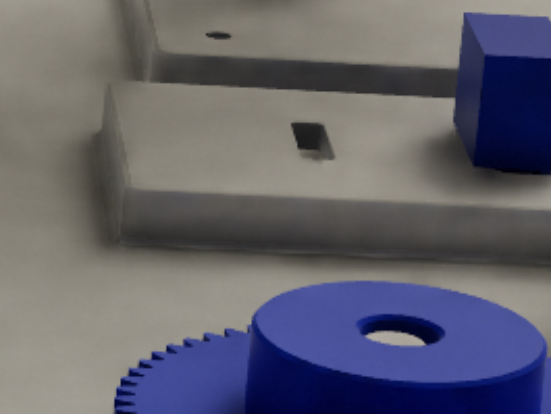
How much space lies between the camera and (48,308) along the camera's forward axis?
1.679 ft

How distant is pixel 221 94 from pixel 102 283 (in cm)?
6.4

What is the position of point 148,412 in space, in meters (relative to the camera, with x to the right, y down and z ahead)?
(-0.014, 0.023, 0.453)

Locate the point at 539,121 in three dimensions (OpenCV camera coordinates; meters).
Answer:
(0.036, -0.012, 0.552)

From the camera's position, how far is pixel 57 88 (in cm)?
60.3

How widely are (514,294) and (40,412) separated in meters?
0.08

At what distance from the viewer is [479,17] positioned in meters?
0.57

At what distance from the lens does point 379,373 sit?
44.1 cm

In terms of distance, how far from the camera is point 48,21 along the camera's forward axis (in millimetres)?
636

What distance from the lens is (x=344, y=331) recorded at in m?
0.45

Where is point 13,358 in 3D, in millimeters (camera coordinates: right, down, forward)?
(-32, 18, 494)

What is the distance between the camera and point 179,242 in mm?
538

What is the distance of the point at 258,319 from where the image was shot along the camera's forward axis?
0.45 m

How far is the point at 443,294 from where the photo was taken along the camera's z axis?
0.47 metres
